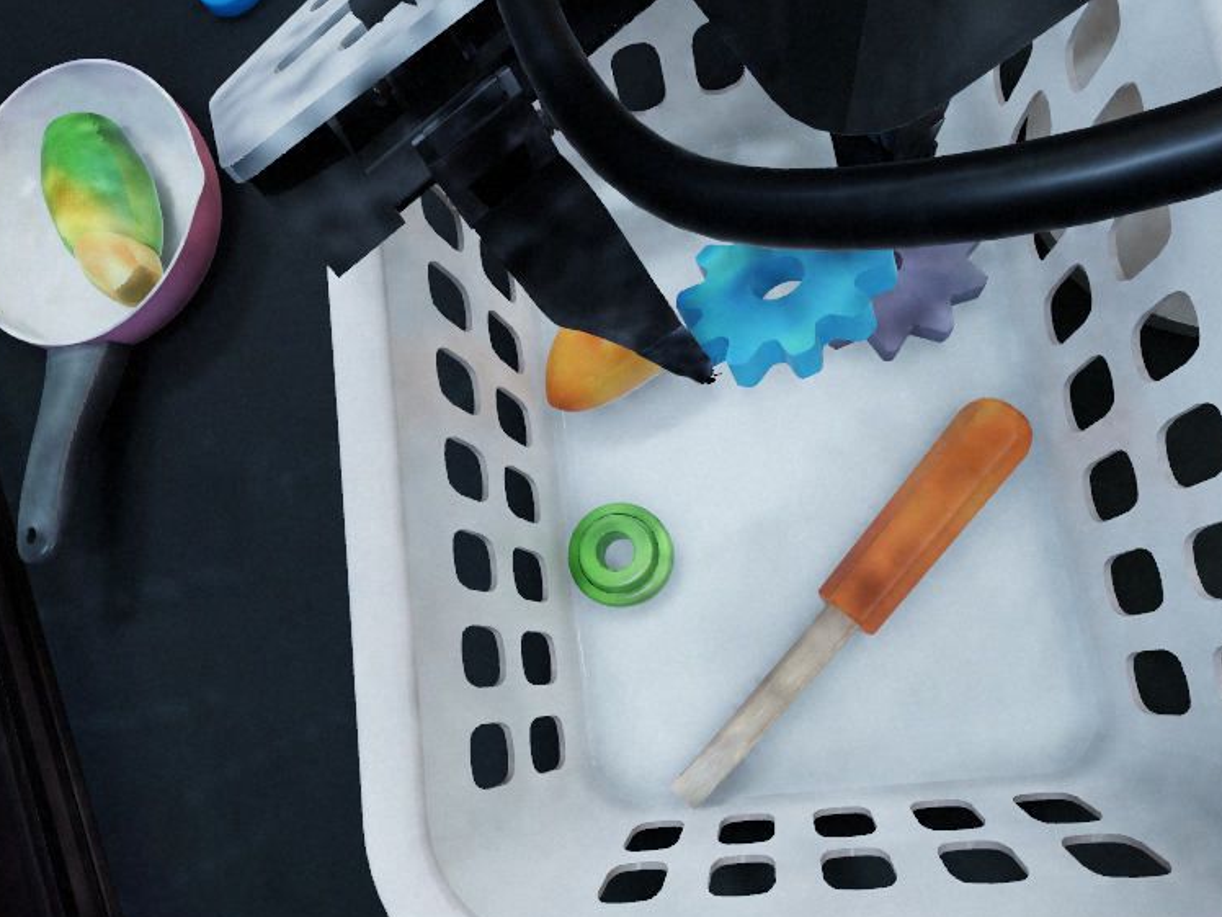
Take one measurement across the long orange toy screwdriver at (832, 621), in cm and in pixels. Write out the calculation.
True size ≈ 14.8 cm
Edge pixels: (682, 799), (1015, 407)
Size in pixels = √((1015 - 682)² + (799 - 407)²) = 514 px
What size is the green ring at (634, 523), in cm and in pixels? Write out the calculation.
True size ≈ 3.4 cm
Edge pixels: (583, 593), (658, 518)
Size in pixels = √((658 - 583)² + (593 - 518)²) = 106 px
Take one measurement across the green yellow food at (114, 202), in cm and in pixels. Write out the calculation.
True size ≈ 4.3 cm
Edge pixels: (57, 231), (155, 183)
Size in pixels = √((155 - 57)² + (231 - 183)²) = 109 px
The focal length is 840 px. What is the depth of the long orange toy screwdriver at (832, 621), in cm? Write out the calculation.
Distance from the camera = focal length × true size / size in pixels = 840 × 14.8 / 514 = 24.2 cm
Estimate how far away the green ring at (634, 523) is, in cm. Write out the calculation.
Distance from the camera = focal length × true size / size in pixels = 840 × 3.4 / 106 = 26.9 cm
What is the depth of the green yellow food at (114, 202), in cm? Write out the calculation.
Distance from the camera = focal length × true size / size in pixels = 840 × 4.3 / 109 = 33.1 cm
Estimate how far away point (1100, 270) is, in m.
0.20
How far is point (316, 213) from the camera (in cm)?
13.5
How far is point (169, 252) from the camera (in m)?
0.35
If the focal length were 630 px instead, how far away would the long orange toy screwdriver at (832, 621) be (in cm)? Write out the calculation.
Distance from the camera = focal length × true size / size in pixels = 630 × 14.8 / 514 = 18.1 cm
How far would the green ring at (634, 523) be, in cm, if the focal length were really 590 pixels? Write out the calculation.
Distance from the camera = focal length × true size / size in pixels = 590 × 3.4 / 106 = 18.9 cm
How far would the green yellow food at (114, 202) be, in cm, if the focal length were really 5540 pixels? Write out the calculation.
Distance from the camera = focal length × true size / size in pixels = 5540 × 4.3 / 109 = 218.6 cm
